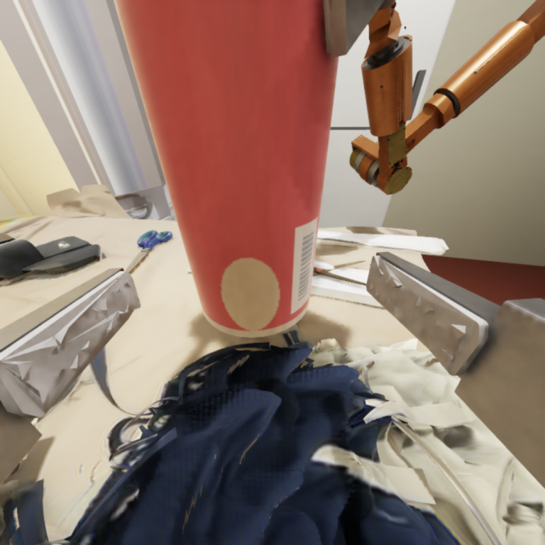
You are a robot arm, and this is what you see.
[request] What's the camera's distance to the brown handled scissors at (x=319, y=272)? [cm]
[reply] 34.4
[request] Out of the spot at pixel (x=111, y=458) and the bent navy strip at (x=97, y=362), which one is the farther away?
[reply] bent navy strip at (x=97, y=362)
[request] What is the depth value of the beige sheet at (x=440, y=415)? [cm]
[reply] 12.2
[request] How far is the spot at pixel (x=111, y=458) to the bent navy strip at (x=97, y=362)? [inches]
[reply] 5.2
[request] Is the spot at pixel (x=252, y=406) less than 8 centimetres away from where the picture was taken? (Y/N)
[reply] N.
